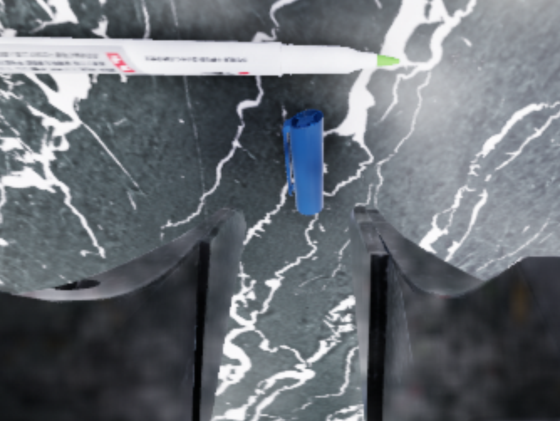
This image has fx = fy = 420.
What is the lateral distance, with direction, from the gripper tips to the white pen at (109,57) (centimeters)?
6 cm to the left.
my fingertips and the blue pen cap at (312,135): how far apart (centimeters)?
About 2 cm.
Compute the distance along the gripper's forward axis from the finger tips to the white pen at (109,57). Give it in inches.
About 1 in.
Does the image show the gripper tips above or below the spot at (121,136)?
Below.
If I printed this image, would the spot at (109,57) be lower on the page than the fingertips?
No.
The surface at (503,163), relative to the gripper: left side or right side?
Right.
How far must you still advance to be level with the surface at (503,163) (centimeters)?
About 2 cm.
